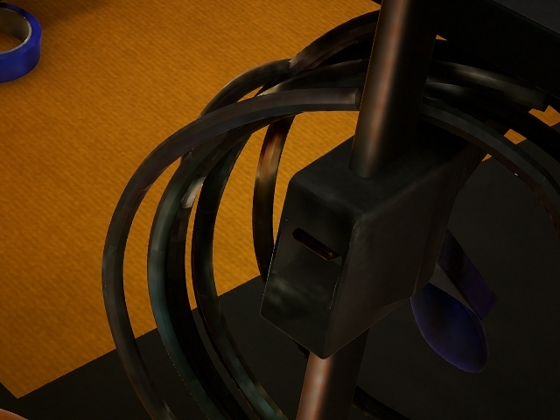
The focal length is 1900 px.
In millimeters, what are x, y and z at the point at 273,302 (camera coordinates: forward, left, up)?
(451, 2, -22)

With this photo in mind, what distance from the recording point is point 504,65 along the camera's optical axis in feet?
1.376

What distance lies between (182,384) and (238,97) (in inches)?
34.86

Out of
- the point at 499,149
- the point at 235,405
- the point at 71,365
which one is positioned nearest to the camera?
the point at 499,149

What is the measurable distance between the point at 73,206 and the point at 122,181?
52 mm

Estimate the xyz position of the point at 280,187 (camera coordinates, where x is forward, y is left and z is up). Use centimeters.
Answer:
(155.6, 0.0, 1.8)

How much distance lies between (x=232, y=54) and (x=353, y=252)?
4.193 feet

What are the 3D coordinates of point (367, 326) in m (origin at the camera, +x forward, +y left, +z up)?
(0.458, -0.021, -0.028)

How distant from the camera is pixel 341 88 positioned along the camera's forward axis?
1.474 ft

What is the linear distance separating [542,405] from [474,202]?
23.5 cm

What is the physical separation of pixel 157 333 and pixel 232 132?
3.044ft

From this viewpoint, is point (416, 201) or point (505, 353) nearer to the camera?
point (416, 201)

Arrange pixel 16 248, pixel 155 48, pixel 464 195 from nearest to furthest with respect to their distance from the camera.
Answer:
1. pixel 16 248
2. pixel 464 195
3. pixel 155 48

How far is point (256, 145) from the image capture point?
5.239ft

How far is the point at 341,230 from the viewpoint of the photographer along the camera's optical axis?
0.428 metres

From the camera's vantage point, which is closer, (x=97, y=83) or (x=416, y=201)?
(x=416, y=201)

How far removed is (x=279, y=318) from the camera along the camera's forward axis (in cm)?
45.2

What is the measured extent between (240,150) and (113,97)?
1134 mm

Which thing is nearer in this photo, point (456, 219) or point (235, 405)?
point (235, 405)

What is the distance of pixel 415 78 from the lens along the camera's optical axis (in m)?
0.427

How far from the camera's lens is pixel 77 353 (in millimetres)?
1381

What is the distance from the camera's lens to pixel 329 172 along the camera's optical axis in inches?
17.13

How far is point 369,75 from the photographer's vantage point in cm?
42.0
